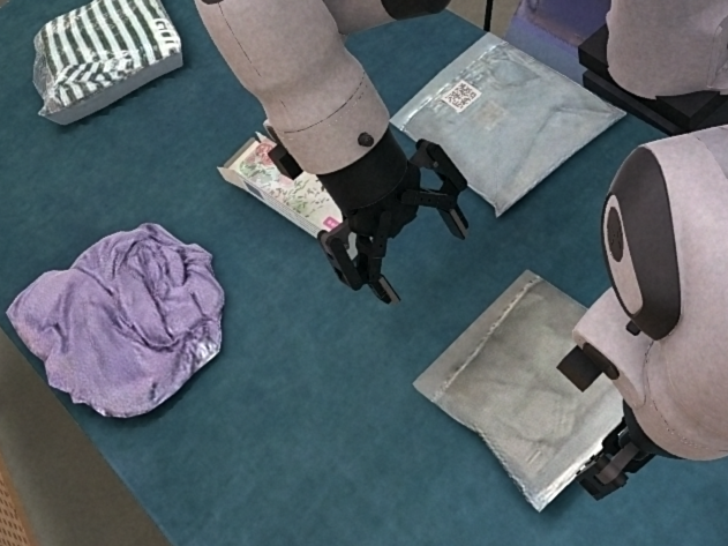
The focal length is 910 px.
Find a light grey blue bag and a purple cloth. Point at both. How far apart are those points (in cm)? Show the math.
Light grey blue bag: pixel (517, 106), depth: about 107.2 cm
Purple cloth: pixel (122, 320), depth: about 103.1 cm
Difference in the image plane: about 51.8 cm
Depth difference = 107.2 - 103.1 = 4.1 cm
Straight-line distance = sqrt(difference in the image plane^2 + depth difference^2) = sqrt(51.8^2 + 4.1^2) = 52.0 cm
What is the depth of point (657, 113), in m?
1.038
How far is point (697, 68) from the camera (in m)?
0.980
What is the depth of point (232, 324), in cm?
104.5
